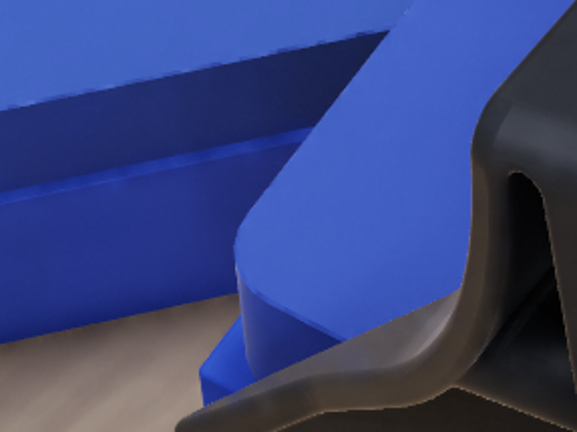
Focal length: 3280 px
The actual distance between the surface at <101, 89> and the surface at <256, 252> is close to 11.1 cm.
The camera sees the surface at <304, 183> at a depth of 36.4 cm.
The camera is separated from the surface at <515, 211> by 25.9 cm.
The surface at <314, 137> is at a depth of 36.8 cm.
